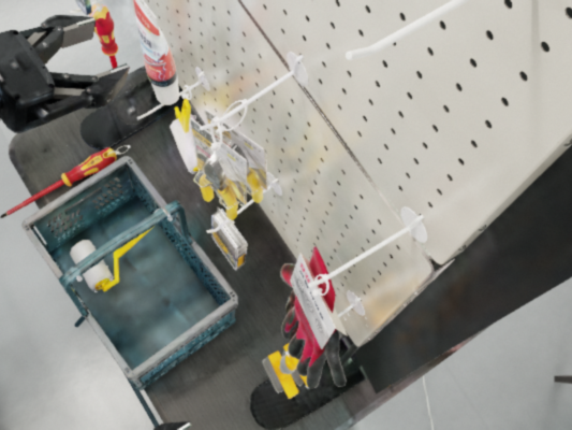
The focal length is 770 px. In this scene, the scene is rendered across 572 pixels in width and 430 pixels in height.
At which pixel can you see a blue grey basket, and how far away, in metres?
(169, 297), 1.299 metres

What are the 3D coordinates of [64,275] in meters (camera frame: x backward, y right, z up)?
(-1.042, -0.302, -0.083)

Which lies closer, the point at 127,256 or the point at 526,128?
the point at 526,128

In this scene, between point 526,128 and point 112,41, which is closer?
point 526,128

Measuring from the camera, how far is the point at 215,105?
101.5cm

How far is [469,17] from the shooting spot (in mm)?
422

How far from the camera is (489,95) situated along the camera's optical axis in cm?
44.5

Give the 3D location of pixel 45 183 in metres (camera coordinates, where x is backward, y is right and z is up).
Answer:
(-1.353, -0.426, 0.056)

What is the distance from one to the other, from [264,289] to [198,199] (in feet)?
0.66

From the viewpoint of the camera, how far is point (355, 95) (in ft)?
2.00

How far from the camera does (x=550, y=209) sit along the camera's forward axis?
0.53 meters

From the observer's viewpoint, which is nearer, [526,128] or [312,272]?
[526,128]

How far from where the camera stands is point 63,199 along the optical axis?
118.7cm

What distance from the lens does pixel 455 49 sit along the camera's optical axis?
1.480 ft

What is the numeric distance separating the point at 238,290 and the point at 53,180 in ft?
1.27

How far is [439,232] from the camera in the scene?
2.015 feet

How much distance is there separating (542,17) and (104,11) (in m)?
0.79

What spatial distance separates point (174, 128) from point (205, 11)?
0.33 metres
